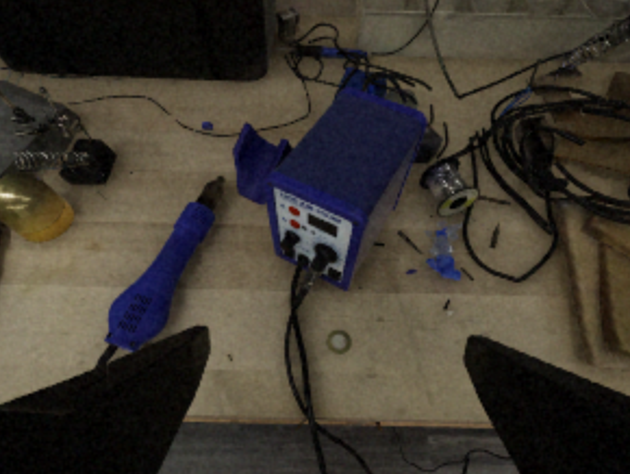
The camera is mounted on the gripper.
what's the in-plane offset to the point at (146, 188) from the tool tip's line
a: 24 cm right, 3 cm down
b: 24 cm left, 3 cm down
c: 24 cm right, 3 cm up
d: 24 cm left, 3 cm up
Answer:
d
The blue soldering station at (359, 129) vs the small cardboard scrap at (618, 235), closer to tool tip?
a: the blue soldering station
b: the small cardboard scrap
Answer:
a
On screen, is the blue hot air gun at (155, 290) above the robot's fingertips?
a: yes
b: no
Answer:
a
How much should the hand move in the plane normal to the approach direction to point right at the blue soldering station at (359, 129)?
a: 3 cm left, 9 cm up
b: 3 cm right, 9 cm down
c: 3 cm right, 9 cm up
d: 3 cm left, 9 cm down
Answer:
c
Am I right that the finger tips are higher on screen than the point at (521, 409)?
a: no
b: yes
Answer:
b
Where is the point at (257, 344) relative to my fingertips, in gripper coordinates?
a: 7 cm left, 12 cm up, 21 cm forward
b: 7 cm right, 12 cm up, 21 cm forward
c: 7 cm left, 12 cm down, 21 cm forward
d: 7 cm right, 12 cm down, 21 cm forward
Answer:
c
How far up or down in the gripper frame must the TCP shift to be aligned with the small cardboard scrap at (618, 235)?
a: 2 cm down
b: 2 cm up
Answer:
a
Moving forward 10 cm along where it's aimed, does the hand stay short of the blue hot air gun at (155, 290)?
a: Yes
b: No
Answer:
a
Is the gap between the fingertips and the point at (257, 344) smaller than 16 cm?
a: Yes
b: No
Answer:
b
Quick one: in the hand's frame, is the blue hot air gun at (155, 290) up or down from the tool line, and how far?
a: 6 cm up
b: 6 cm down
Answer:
b
